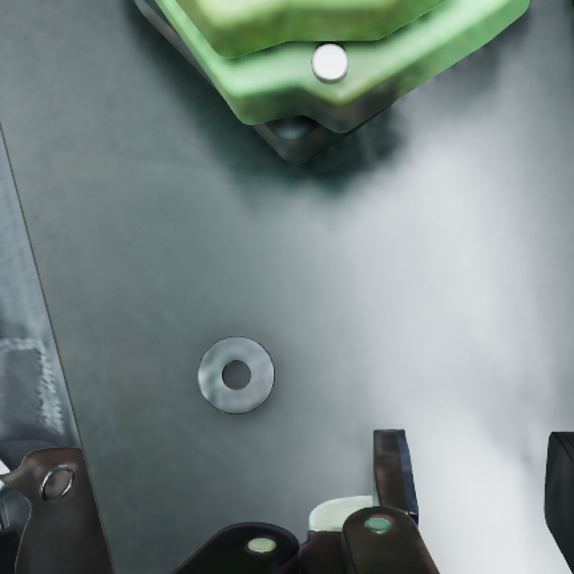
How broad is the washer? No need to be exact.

0.02 metres

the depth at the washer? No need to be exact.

0.18 metres

